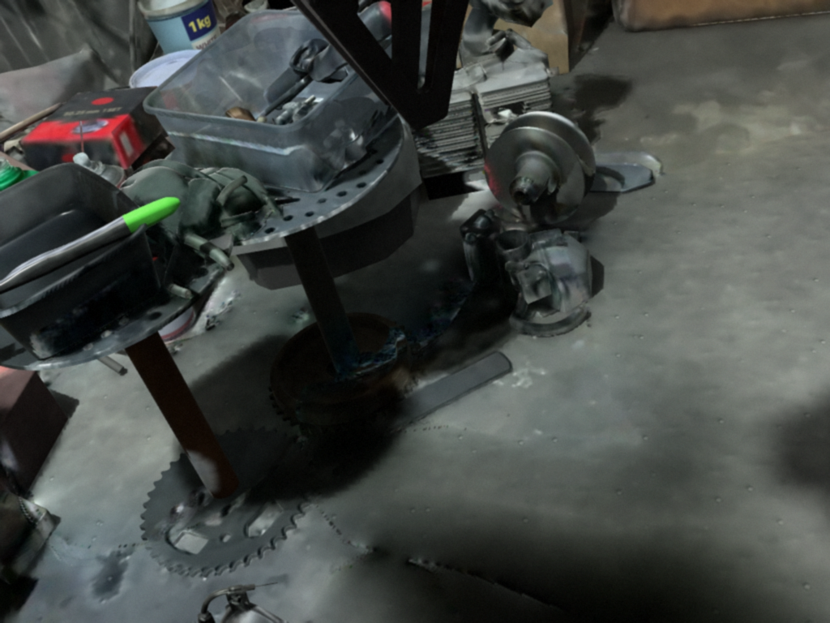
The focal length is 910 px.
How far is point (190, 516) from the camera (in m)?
0.788
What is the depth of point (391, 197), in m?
0.956
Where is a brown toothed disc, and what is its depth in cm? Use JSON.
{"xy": [364, 347], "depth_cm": 89.6}
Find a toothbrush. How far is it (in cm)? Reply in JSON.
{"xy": [41, 265], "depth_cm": 56.0}
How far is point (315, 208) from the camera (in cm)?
66.6
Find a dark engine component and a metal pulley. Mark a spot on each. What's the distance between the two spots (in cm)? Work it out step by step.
Dark engine component: at (484, 268), depth ≈ 92.5 cm
Metal pulley: at (554, 152), depth ≈ 93.6 cm
Gap across the image ≈ 14.1 cm
Depth gap = 93.6 − 92.5 = 1.1 cm
Total distance = √(gap across the image² + depth gap²) = √(14.1² + 1.1²) = 14.1 cm
